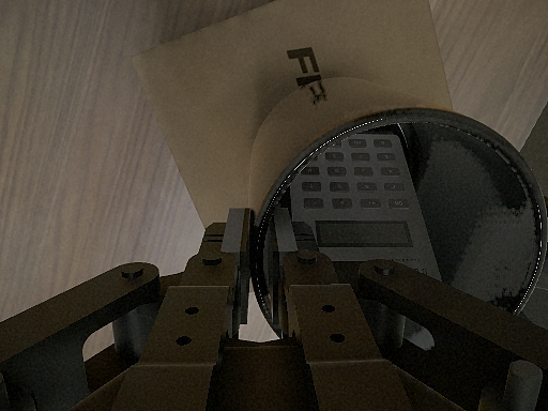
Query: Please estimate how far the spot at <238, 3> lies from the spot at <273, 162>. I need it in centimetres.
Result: 20.8
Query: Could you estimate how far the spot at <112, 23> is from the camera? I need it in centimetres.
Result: 31.8
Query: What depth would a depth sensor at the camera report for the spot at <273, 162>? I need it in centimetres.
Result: 15.0
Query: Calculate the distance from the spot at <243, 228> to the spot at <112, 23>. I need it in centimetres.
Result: 24.1
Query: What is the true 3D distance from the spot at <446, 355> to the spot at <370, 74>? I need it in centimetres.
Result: 18.3
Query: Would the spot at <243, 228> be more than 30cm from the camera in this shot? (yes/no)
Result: No.
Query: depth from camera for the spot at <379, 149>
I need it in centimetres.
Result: 22.5
